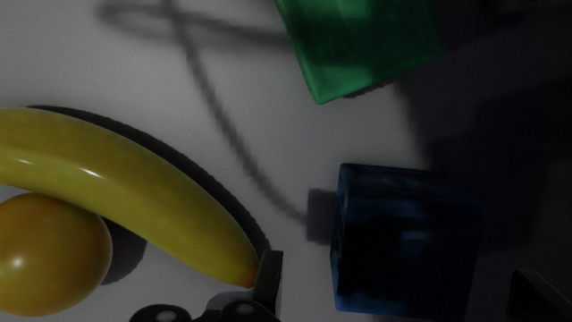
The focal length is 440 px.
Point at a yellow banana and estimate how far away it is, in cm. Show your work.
Location: (161, 204)
Endpoints: (115, 222), (147, 149)
Size in the image = √((147 - 115)² + (222 - 149)²) = 80 px
Physical size ≈ 3.7 cm
Depth = focal length × physical size / size in the image = 440 × 3.7 / 80 = 20.4 cm
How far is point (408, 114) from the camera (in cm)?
22.5
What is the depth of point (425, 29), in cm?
16.5
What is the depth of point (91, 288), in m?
0.209
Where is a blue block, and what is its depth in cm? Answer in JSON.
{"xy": [392, 247], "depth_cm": 18.4}
